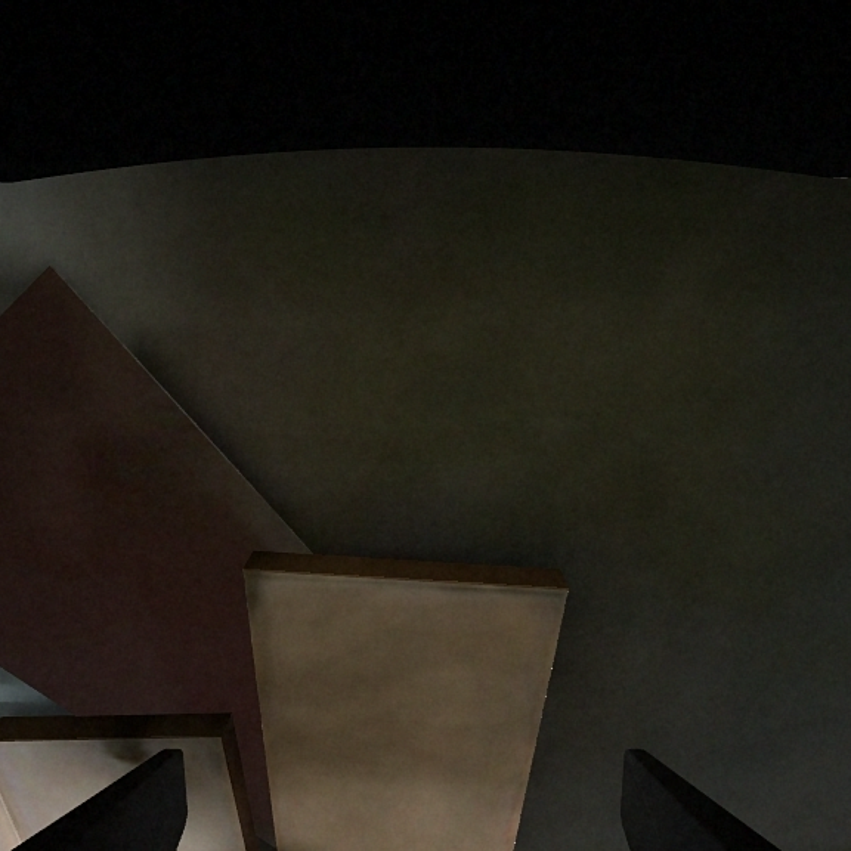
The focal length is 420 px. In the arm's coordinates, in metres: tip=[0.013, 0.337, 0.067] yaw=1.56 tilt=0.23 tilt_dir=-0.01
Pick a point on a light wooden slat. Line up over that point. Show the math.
Light wooden slat: pixel (461, 695)
Where the gripper would land: (405, 721)
Gap right in the picture: about 0.011 m
Gap up in the picture: about 0.007 m
Picture right, in the arm's axes = (cos(yaw), sin(yaw)) = (cos(1.56), sin(1.56)) = (0.011, 1.000)
Picture up, in the arm's axes = (-sin(yaw), cos(yaw)) = (-1.000, 0.011)
Move = gap right * picture right + gap up * picture up = 0.011 * (0.011, 1.000) + 0.007 * (-1.000, 0.011) = (-0.007, 0.011) m
Goal = tip + move = (0.013, 0.337) + (-0.007, 0.011) = (0.006, 0.348) m
Length of the move = sqrt((-0.007)^2 + 0.011^2) = 0.013 m
Lined up before moving (within 0.02 m)? 0.013 < 0.02, so yes
